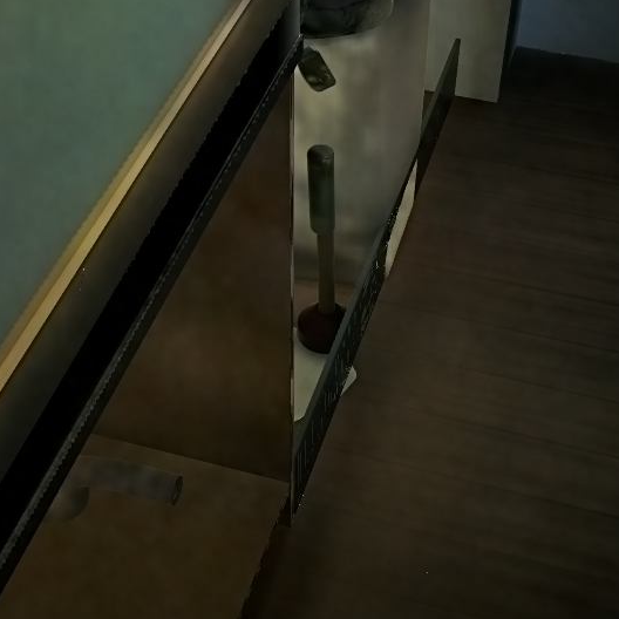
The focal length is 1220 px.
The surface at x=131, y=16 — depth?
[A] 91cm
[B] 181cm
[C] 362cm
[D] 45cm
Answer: [A] 91cm
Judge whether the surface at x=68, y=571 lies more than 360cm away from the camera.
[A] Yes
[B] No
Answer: [B] No
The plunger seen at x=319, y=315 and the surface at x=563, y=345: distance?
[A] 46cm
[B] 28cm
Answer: [A] 46cm
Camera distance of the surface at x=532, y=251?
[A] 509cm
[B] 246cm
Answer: [B] 246cm
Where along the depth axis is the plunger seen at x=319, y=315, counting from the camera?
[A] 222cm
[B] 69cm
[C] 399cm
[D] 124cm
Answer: [A] 222cm
